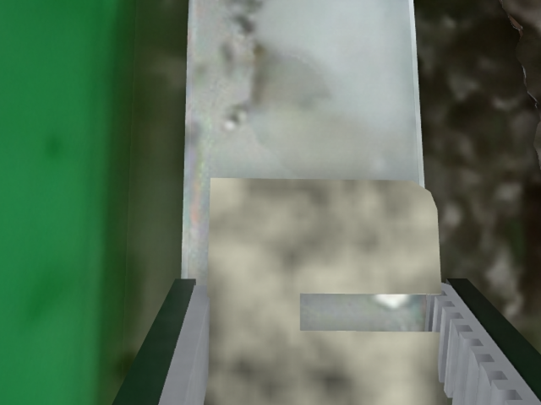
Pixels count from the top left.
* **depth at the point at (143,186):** 14.4 cm.
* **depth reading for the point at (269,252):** 9.3 cm.
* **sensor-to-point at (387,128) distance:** 12.2 cm.
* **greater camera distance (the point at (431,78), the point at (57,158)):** The point at (431,78).
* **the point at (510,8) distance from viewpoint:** 15.1 cm.
